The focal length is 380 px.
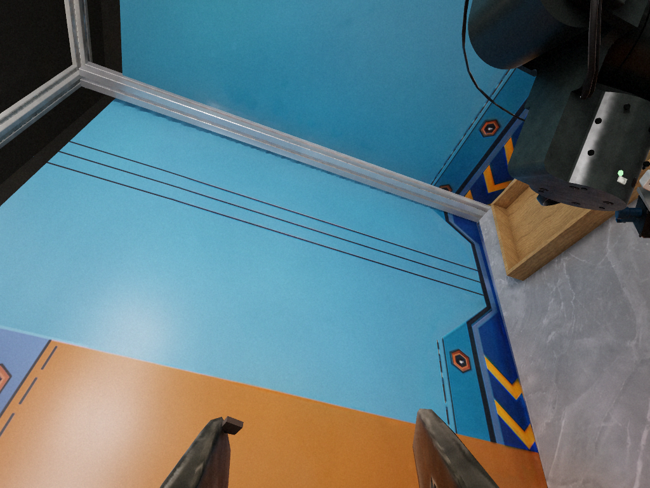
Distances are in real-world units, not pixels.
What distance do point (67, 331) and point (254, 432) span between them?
0.29 metres

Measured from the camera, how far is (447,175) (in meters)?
0.98

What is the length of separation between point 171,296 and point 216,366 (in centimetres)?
13.8

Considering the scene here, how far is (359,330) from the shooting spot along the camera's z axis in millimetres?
683

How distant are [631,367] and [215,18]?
920 mm

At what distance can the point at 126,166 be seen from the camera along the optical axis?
2.496ft

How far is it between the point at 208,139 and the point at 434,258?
596mm

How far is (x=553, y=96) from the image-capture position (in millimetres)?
242

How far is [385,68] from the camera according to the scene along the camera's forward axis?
2.650ft

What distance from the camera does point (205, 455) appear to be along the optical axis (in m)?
0.08

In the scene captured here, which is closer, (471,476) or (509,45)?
(471,476)

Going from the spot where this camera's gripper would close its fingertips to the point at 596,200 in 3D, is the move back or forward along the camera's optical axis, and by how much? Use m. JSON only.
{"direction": "forward", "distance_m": 0.153}

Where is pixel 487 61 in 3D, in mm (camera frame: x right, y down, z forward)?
(114, -127, 267)

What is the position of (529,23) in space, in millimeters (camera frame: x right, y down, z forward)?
(116, -125, 218)

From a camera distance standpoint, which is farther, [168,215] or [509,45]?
[168,215]

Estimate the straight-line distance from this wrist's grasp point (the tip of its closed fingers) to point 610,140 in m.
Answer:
0.24

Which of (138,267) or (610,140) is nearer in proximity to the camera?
(610,140)

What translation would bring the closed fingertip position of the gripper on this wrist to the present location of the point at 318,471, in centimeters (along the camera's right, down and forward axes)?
(-0.7, 25.7, 41.7)

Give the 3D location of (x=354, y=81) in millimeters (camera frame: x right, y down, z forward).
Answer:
(64, -352, 832)

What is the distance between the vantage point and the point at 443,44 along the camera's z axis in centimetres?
76.5

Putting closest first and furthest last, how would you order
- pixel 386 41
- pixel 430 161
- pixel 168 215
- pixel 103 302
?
pixel 103 302, pixel 168 215, pixel 386 41, pixel 430 161

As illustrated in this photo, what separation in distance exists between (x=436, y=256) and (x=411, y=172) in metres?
0.23

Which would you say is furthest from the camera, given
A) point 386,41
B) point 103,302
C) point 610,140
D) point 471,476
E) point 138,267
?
point 386,41

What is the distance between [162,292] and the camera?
0.61 meters

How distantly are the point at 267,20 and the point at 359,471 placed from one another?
808 millimetres

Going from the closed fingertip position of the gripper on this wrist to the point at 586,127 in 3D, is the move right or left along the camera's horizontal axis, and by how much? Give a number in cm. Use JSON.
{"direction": "right", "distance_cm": 15.9}

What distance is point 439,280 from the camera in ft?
2.76
